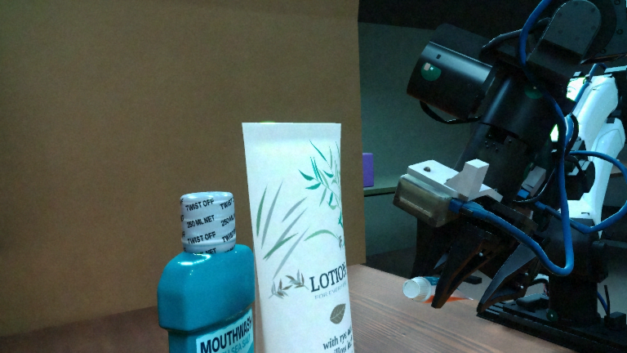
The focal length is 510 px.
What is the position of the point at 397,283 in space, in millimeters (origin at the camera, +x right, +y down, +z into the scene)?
(172, 221, 1058)

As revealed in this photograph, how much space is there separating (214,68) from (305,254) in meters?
0.87

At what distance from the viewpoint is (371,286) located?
1.05 m

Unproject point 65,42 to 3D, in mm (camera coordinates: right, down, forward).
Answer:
(-426, -229, 883)

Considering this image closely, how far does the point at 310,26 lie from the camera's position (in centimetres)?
113.6

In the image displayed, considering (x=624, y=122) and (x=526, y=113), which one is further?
(x=624, y=122)

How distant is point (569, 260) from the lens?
43.0 cm

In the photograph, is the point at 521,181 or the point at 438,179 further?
the point at 521,181

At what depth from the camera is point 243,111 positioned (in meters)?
1.06

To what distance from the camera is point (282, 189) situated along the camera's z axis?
0.686ft

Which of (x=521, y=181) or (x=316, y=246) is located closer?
(x=316, y=246)

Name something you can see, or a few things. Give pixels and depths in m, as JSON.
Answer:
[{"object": "white lotion tube", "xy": [280, 161], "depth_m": 0.211}]

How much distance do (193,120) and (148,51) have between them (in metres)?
0.15

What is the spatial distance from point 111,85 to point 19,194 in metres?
0.24

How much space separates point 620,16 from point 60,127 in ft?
2.73

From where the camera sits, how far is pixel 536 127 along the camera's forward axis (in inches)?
16.48

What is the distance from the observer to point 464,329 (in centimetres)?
80.0

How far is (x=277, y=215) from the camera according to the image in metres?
0.21
